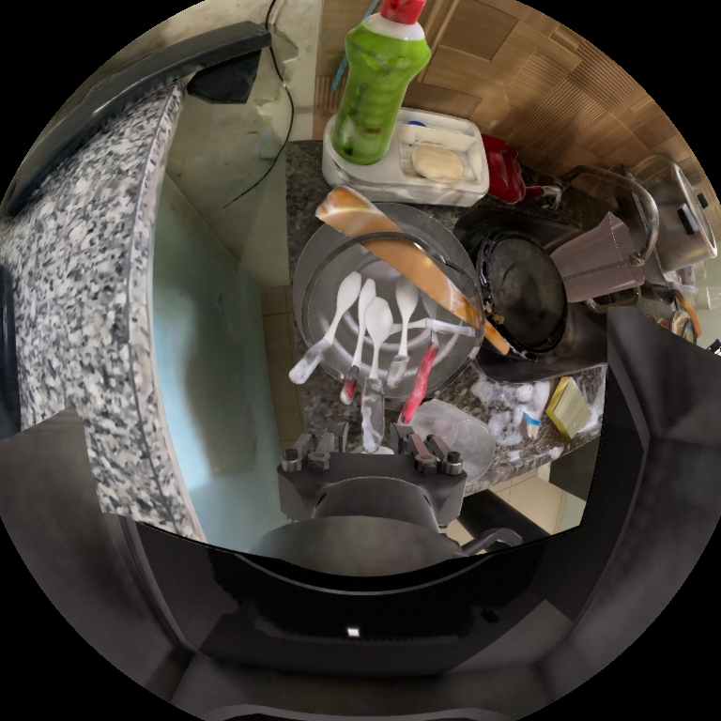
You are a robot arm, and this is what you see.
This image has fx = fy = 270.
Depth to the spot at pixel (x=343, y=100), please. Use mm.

~177 millimetres

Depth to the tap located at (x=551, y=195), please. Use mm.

~295 millimetres

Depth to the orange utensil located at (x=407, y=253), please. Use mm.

~283 millimetres

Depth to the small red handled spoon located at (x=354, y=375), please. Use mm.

~270 millimetres

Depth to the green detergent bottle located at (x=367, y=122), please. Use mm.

~190 millimetres

